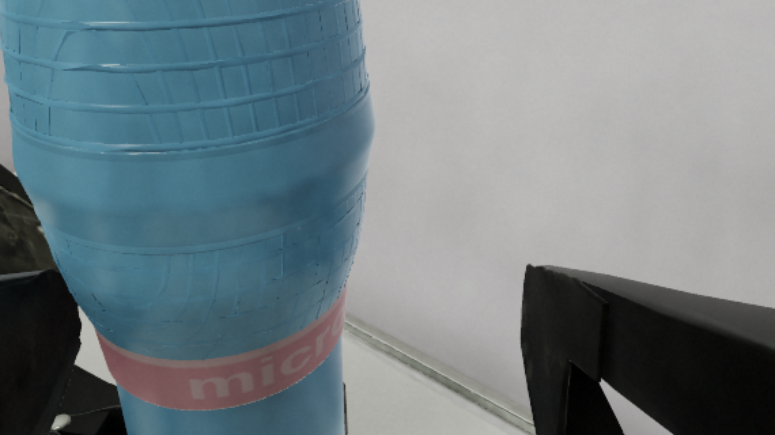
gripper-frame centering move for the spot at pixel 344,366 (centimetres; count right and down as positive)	[-2.0, 23.1]
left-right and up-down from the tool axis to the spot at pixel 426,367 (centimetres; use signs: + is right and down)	[4.2, 25.2]
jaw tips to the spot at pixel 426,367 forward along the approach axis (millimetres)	352
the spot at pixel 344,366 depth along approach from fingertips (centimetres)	32.4
